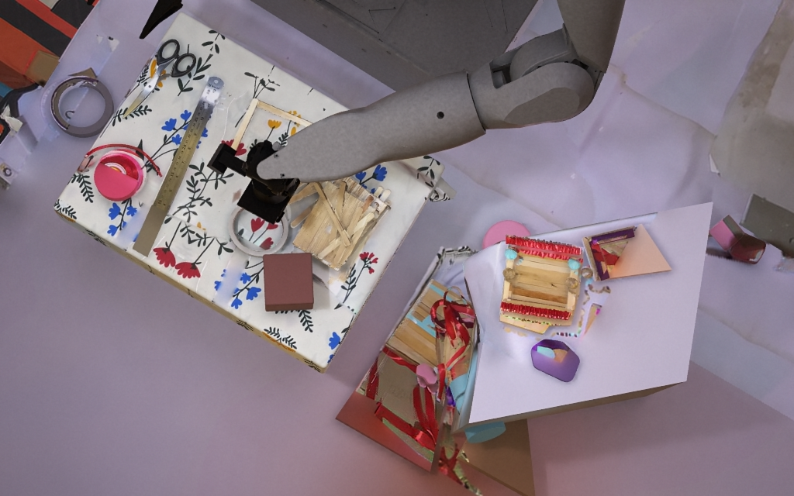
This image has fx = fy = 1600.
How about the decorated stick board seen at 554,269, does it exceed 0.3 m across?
No.

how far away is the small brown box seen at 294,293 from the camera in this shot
2.55 m.

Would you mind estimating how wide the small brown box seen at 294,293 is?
0.08 m.

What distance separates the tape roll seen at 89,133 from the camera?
2.84 m.

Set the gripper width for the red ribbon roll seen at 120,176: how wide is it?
0.07 m.

